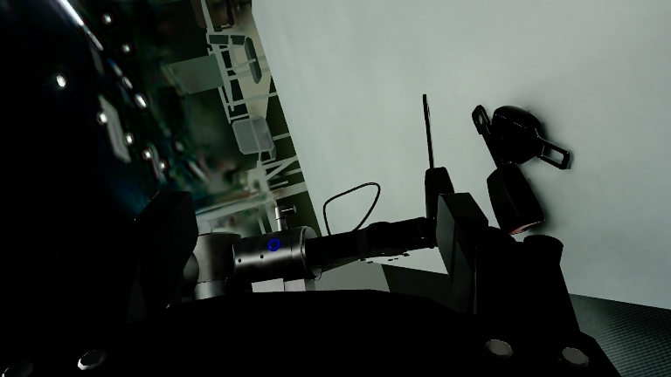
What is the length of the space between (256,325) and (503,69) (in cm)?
48.7

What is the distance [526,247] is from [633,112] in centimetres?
32.8

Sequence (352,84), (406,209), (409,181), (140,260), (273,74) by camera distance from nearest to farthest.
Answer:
(140,260)
(409,181)
(406,209)
(352,84)
(273,74)

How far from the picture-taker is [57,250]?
10.0 cm

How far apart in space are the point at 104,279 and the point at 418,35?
2.069 ft

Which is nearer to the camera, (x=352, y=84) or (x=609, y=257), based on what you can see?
(x=609, y=257)

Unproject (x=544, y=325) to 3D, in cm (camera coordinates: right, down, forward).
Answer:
(3.3, 2.1, 7.1)

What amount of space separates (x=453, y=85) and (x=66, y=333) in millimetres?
587

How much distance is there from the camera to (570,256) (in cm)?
47.9

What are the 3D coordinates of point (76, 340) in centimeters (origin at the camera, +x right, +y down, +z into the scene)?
(-4.1, 2.4, 7.2)

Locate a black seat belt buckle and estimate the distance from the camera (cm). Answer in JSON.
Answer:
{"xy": [440, 178], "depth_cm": 44.2}

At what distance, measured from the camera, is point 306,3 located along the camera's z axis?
3.832ft

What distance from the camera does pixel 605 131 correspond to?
38.8cm

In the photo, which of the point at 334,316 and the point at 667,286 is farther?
the point at 667,286

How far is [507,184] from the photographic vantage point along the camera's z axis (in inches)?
19.85

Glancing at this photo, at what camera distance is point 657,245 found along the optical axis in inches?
14.67

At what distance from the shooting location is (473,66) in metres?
0.545

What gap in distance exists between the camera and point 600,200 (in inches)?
16.39
